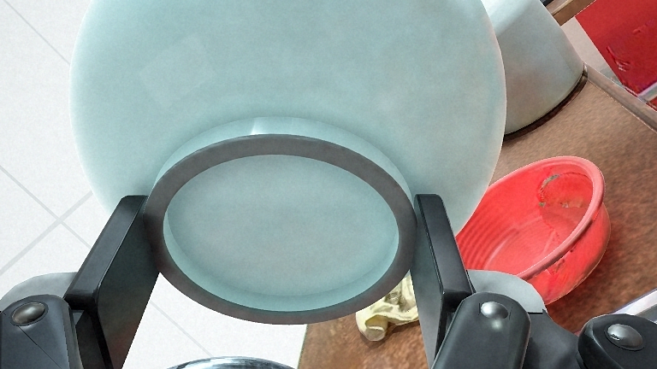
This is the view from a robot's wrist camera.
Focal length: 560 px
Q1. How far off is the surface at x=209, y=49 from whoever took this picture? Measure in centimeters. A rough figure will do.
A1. about 11 cm

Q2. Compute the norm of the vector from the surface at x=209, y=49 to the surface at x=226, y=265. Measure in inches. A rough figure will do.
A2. about 2 in

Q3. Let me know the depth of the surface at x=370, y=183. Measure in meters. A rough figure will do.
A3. about 0.12 m

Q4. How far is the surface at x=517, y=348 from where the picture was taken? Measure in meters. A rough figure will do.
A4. about 0.08 m

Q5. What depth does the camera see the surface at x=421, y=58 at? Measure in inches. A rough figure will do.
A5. about 5 in

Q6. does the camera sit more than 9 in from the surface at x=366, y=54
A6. no

